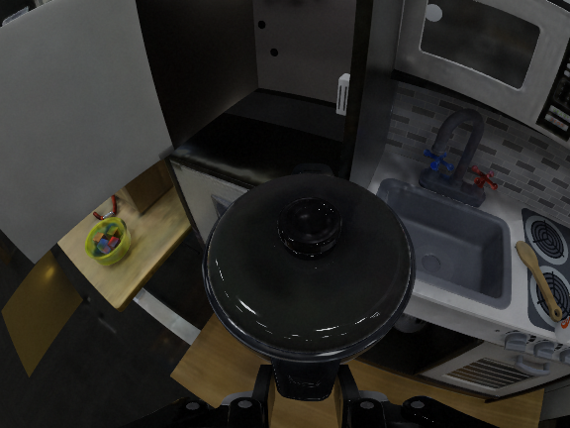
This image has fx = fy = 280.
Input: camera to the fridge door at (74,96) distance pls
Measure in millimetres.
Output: 228 mm.
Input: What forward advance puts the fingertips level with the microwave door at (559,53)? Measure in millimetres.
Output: 12 mm.
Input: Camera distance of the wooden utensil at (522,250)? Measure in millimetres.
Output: 363 mm.
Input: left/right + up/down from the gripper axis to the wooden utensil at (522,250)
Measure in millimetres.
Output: 368 mm right / 47 mm up.
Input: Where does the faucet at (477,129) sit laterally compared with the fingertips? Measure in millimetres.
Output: 261 mm right.
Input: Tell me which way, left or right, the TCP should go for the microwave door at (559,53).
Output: Right.
